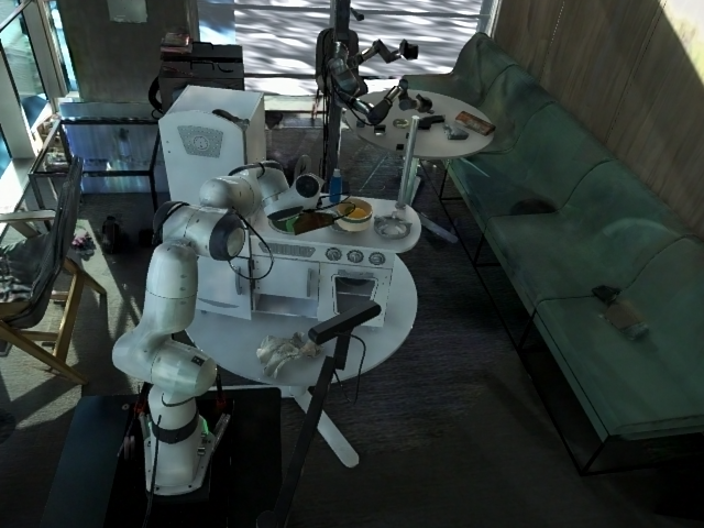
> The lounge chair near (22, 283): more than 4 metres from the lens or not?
Nope
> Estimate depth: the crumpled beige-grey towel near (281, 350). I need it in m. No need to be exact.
1.9 metres
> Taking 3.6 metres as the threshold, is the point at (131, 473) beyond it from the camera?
Nope
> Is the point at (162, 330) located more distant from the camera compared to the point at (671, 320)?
Nope
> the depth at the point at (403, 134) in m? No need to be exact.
3.4 metres
